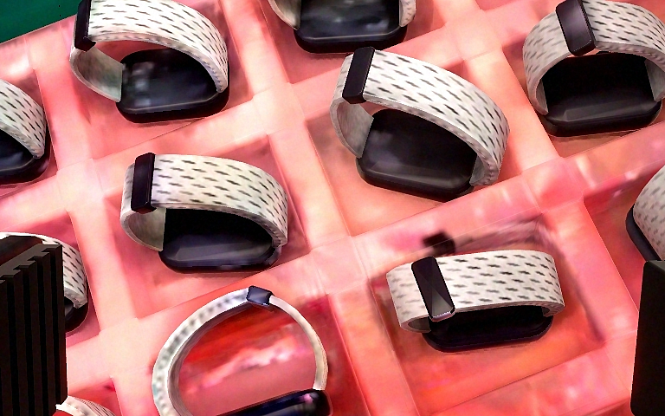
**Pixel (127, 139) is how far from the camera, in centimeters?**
37.4 centimeters.

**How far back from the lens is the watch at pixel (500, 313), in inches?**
12.3 inches.

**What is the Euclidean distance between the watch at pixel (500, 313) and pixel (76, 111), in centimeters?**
20.2 centimeters.

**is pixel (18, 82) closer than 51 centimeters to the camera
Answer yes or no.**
Yes.

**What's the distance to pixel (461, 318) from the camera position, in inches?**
12.4 inches.

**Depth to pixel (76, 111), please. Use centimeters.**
35.2 centimeters.

